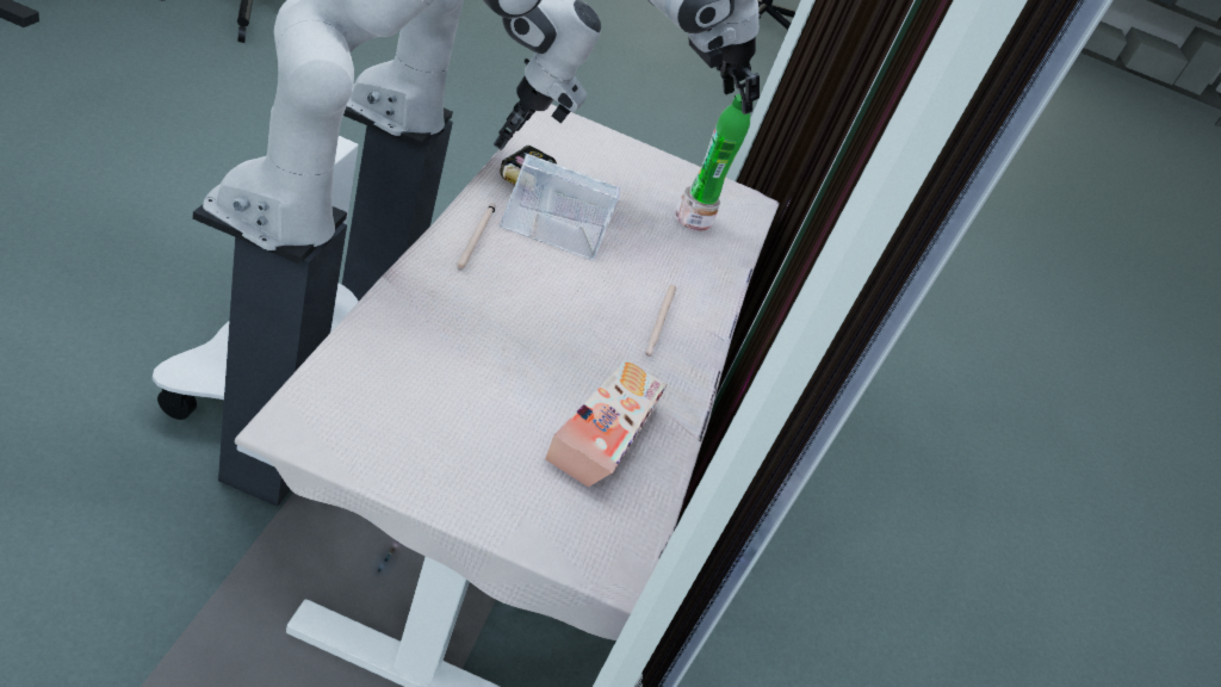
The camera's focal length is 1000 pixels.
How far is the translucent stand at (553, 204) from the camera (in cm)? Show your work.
Physical size ≈ 19.8 cm
Edges: (512, 190), (608, 224)
Size in pixels = √((608 - 512)² + (224 - 190)²) = 102 px
Depth = focal length × physical size / size in pixels = 1000 × 19.8 / 102 = 194.1 cm
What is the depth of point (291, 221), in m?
1.695
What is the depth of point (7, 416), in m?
2.108
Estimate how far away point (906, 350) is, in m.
3.325
